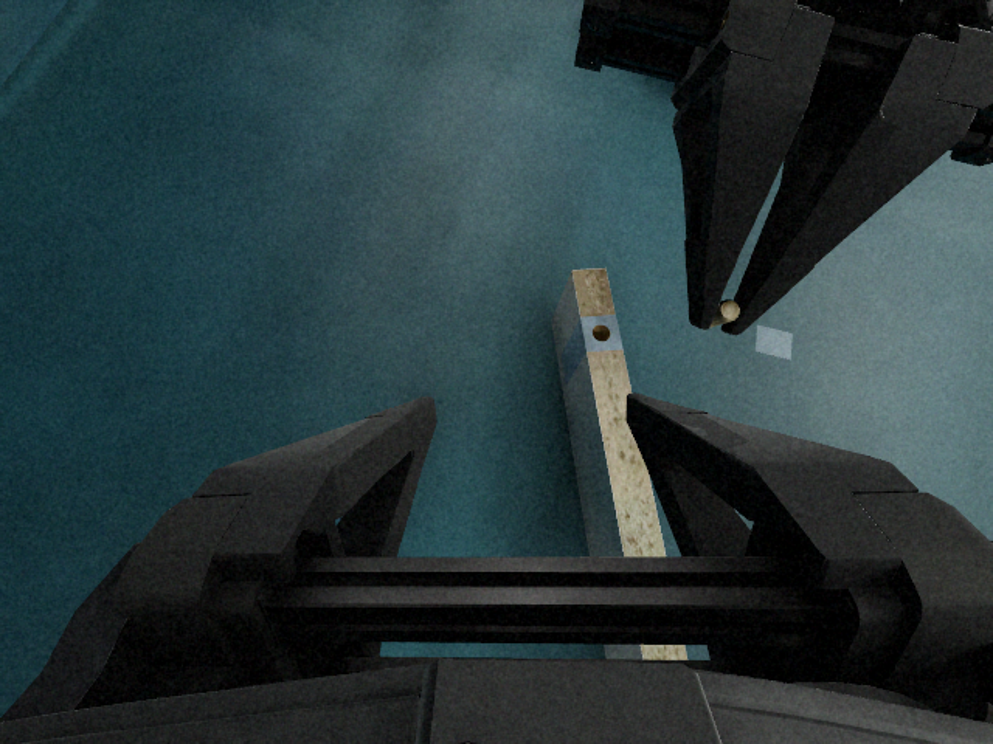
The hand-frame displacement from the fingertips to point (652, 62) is 0.040 m to the right, 0.102 m up and 0.068 m forward.
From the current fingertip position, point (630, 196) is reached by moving 0.065 m to the right, 0.037 m up and 0.194 m forward.
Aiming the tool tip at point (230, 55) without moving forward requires 0.198 m to the left and 0.116 m up.
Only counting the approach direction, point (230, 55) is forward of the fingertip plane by 0.244 m.
